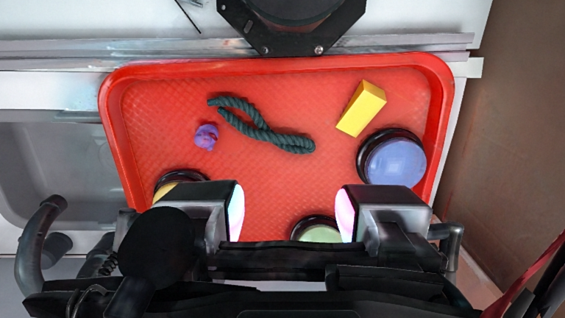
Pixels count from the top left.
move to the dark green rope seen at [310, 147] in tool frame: 0.031 metres right, 0.037 metres down, 0.213 metres forward
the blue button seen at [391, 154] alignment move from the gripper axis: 0.124 metres right, 0.038 metres down
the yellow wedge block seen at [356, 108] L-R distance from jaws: 0.083 metres right
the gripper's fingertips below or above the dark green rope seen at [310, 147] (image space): below
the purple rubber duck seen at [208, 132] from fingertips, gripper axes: 0.091 metres left, 0.015 metres down, 0.201 metres forward
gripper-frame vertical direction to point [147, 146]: down
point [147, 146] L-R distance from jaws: 0.178 metres left
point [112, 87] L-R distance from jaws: 0.196 metres left
